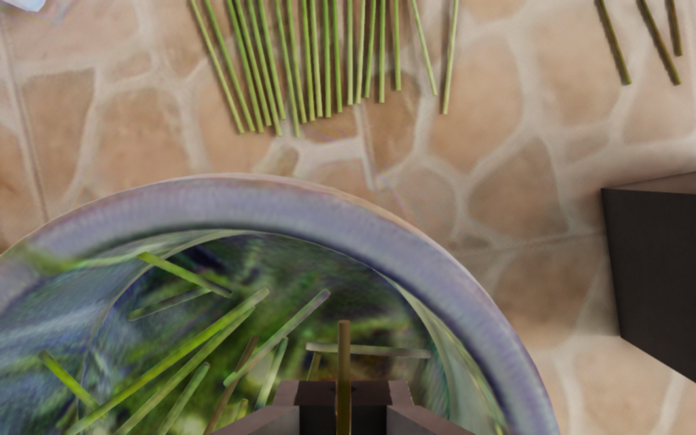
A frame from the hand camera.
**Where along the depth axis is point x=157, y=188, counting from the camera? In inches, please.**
approx. 6.7 inches

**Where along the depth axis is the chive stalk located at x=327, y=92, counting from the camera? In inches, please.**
approx. 17.0 inches

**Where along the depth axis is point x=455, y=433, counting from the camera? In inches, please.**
approx. 3.8 inches

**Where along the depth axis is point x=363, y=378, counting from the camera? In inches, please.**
approx. 9.3 inches

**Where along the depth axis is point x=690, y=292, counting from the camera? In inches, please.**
approx. 13.5 inches

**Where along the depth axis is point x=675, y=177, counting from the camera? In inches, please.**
approx. 16.5 inches

